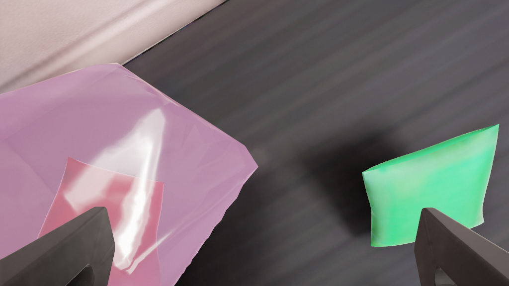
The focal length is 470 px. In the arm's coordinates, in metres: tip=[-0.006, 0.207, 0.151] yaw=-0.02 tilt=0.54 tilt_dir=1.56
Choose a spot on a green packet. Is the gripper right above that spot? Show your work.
Green packet: at (429, 178)
Spot straight below the gripper: (267, 189)
Error right in the picture ≈ 0.054 m
Error up in the picture ≈ 0.009 m
Picture right, in the arm's axes = (cos(yaw), sin(yaw)) = (cos(-0.02), sin(-0.02)) = (1.000, -0.020)
Picture up, in the arm's axes = (-sin(yaw), cos(yaw)) = (0.020, 1.000)
Move = error right × picture right + error up × picture up = 0.054 × (1.000, -0.020) + 0.009 × (0.020, 1.000) = (0.054, 0.008) m
Goal = tip + move = (-0.006, 0.207) + (0.054, 0.008) = (0.048, 0.215) m
Length of the move = √(0.054² + 0.008²) = 0.055 m
Lined up (within 0.02 m)? 0.055 ≥ 0.02, so no
